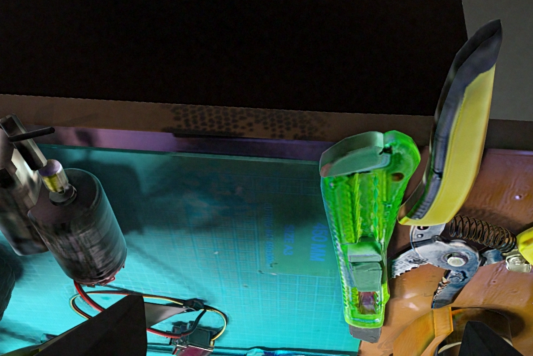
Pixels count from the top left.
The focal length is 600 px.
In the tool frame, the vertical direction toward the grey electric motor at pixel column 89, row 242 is down.
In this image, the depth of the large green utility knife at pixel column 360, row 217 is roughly 250 mm.
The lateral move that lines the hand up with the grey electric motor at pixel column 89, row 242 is 88 mm left.
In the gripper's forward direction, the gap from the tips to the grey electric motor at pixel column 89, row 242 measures 105 mm.
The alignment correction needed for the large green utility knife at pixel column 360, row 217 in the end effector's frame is 20 mm right and 52 mm down.
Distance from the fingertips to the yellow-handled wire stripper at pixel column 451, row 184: 122 mm.
